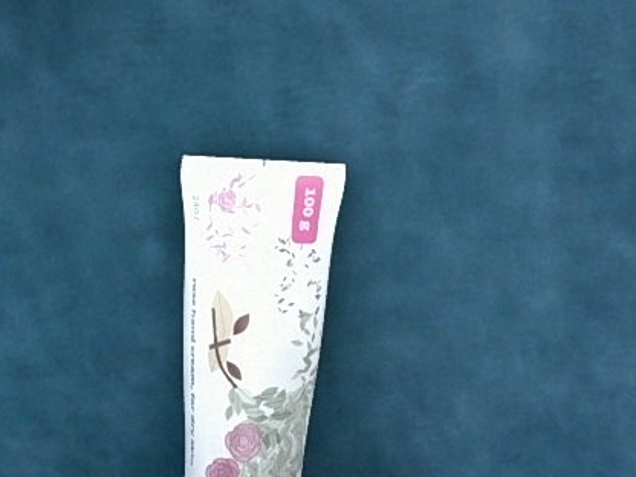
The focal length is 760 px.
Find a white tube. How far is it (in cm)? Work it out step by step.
Location: (233, 223)
Edges: (183, 371), (316, 371)
Apparent size = 316 - 183 = 133 px
Physical size: about 4.2 cm
Depth = focal length * physical size / apparent size = 760 * 4.2 / 133 = 24.0 cm
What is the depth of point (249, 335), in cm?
23.6
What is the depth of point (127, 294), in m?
0.260
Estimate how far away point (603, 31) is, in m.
0.246
